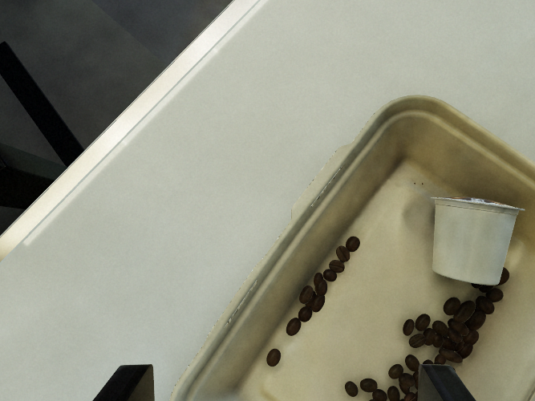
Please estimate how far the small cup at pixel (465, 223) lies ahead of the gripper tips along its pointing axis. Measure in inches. roughly 4.4 in
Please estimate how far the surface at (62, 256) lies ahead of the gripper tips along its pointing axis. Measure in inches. roughly 5.7 in
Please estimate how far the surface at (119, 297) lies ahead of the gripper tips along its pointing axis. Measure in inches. roughly 5.5 in
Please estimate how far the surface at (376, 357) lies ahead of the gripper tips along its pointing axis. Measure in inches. roughly 5.1 in
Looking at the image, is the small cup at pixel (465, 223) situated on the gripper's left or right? right
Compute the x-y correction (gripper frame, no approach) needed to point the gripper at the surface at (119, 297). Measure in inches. left by 4.3 in, then down by 1.4 in
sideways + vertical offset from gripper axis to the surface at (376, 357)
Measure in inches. right by 2.2 in, then down by 2.8 in
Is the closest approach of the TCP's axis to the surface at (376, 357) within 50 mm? no
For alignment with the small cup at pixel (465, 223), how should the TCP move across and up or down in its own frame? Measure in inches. right by 3.9 in, then up by 0.8 in
